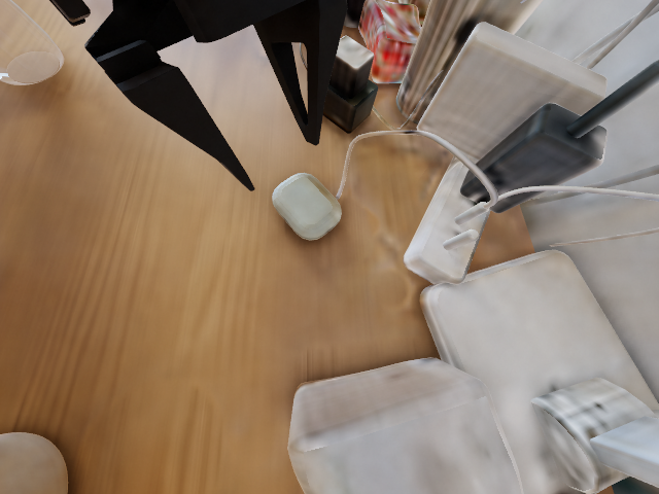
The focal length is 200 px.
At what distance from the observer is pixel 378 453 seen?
0.087 m

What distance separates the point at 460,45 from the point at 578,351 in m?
0.241

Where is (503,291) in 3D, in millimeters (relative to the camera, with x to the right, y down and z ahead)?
(132, 34, 151)

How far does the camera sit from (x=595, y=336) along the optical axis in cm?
14.8

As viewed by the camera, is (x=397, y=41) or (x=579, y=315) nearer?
(x=579, y=315)

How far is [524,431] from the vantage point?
0.127 meters

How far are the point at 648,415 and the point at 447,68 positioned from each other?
0.268m

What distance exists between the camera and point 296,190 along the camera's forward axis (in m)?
0.162

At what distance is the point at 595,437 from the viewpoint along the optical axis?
11.1 centimetres

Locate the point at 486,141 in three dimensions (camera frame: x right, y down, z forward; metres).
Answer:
(0.126, -0.084, 0.159)

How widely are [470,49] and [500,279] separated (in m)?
0.157

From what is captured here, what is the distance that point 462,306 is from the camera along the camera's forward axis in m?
0.146

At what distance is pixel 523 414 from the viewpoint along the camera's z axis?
0.425ft

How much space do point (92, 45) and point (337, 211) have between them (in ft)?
0.469

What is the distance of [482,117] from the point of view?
0.147 meters

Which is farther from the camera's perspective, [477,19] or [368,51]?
[368,51]

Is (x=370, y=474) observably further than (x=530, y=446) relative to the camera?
No
